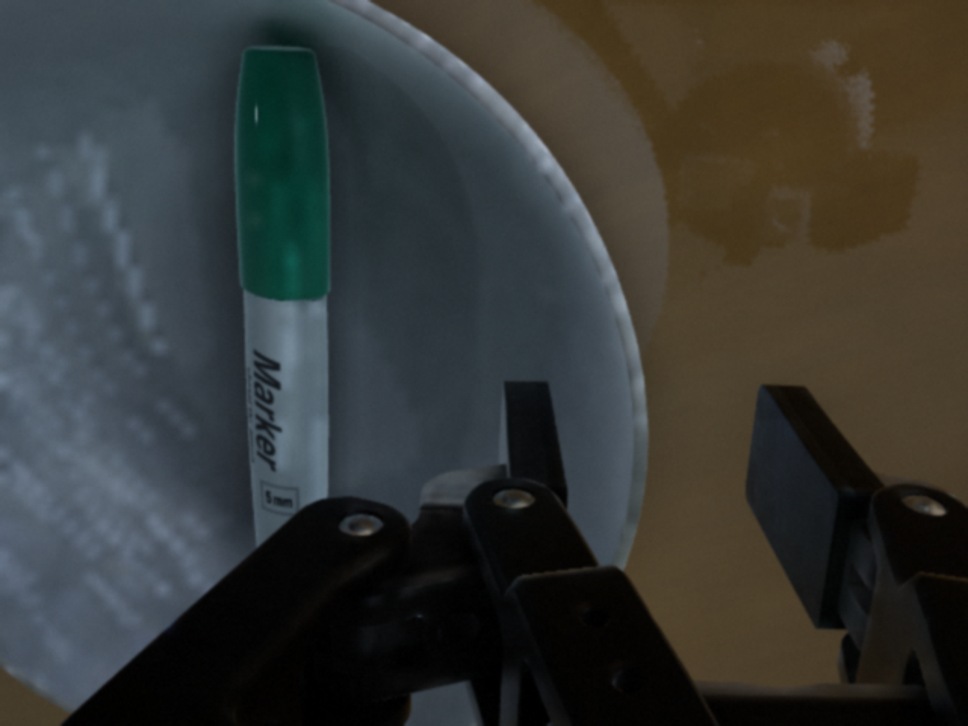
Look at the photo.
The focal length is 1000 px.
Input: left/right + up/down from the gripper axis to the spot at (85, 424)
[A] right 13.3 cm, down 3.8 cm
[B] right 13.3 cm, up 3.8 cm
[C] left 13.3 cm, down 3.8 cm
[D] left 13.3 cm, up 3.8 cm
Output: [C] left 13.3 cm, down 3.8 cm
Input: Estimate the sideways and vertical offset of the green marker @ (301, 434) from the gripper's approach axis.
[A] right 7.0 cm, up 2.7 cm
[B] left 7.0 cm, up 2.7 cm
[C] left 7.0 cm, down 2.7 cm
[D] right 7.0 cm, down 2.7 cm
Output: [C] left 7.0 cm, down 2.7 cm
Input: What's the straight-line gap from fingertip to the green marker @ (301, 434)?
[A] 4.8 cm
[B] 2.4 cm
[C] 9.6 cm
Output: [C] 9.6 cm
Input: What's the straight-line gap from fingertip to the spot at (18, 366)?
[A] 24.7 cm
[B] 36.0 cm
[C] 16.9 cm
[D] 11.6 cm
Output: [C] 16.9 cm
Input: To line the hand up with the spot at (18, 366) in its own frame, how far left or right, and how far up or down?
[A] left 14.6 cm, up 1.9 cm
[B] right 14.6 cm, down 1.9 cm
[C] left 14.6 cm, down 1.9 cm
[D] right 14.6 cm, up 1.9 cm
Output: [C] left 14.6 cm, down 1.9 cm
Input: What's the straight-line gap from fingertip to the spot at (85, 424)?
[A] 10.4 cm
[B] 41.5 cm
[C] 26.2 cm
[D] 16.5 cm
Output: [D] 16.5 cm
